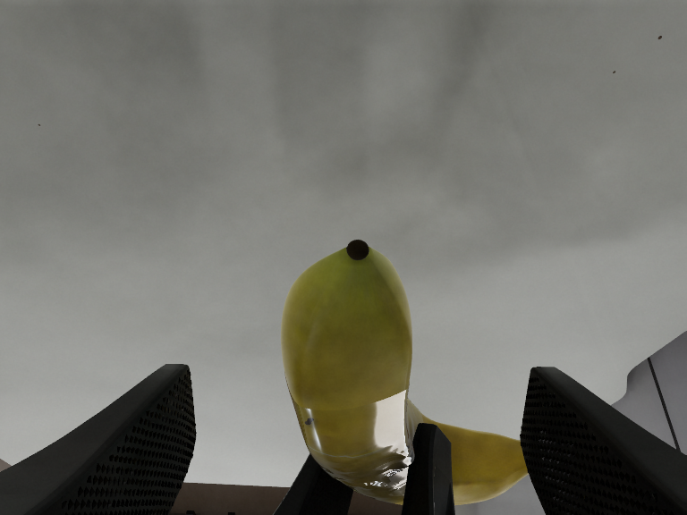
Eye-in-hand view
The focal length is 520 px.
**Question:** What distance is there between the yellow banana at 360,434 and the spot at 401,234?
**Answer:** Straight line: 5.1 inches.

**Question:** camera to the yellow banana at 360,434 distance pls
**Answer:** Somewhere near 5.5 inches.

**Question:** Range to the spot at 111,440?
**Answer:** The depth is 3.4 inches.

